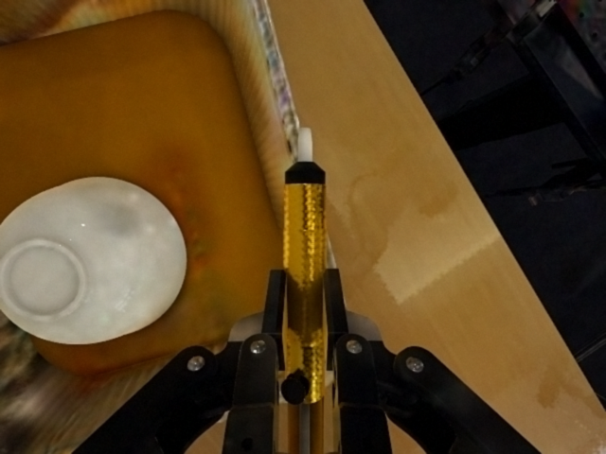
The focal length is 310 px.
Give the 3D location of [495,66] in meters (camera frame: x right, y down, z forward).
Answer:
(0.671, -0.559, 1.063)

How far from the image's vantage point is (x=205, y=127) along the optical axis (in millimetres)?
238

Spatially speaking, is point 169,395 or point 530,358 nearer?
point 169,395

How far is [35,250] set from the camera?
17.7 centimetres

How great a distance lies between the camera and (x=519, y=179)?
1.108 m

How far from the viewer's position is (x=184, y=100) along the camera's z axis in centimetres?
23.5

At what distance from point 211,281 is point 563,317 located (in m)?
1.454

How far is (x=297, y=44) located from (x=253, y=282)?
0.194 metres

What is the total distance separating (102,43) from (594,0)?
18.67 inches

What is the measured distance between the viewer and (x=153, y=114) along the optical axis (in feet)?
0.768

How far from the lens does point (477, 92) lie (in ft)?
3.499

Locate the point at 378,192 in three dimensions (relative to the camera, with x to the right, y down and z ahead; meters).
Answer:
(0.064, -0.029, 0.259)

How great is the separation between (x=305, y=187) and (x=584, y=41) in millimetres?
398

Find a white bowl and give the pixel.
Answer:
(62, 272)

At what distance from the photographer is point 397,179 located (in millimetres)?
259

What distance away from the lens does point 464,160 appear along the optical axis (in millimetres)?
1086

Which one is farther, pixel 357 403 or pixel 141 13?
pixel 141 13

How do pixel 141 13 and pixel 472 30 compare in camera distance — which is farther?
pixel 472 30
